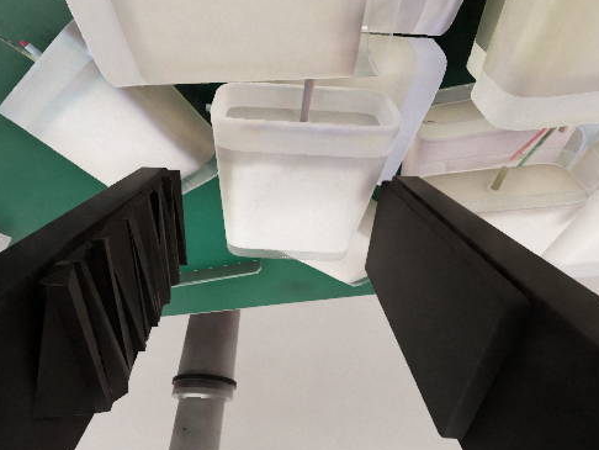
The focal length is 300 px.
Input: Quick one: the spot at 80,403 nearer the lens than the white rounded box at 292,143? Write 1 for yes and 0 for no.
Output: 1
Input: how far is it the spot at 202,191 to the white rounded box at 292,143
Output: 0.072 m.
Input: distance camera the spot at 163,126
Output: 0.079 m.
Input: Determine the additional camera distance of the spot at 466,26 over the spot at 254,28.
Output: 0.035 m.
